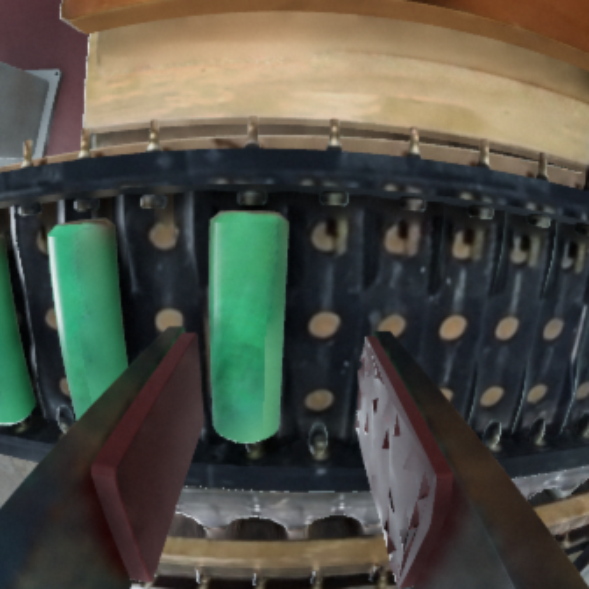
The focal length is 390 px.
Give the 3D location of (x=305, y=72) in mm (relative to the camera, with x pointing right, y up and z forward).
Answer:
(5, 92, 143)

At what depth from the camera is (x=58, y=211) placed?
0.10 meters

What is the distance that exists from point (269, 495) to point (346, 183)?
129 mm

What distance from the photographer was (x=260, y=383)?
0.10m

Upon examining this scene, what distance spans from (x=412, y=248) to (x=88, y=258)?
0.09 metres

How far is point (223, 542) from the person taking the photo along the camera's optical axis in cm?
15.4

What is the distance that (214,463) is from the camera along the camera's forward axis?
0.11 m

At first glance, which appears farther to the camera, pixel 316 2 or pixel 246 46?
pixel 246 46

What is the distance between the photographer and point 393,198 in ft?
0.35

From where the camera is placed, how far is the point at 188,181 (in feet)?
0.29

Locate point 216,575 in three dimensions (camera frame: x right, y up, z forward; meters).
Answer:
(-0.036, -0.129, 0.144)

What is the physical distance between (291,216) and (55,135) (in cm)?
63.2

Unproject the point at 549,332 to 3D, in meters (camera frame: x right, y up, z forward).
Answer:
(0.090, -0.012, 0.116)

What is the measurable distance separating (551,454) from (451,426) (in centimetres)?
11.0

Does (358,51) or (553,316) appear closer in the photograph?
(553,316)

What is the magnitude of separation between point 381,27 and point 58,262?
152 millimetres

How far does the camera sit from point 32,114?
1.577 ft

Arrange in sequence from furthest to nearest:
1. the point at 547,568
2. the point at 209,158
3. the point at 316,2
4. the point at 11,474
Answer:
the point at 11,474, the point at 316,2, the point at 209,158, the point at 547,568

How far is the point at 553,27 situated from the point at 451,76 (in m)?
0.05

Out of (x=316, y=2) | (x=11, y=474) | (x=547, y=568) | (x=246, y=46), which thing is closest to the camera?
(x=547, y=568)

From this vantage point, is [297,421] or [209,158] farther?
[297,421]

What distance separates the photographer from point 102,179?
0.09m

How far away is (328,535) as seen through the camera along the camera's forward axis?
17.3 centimetres
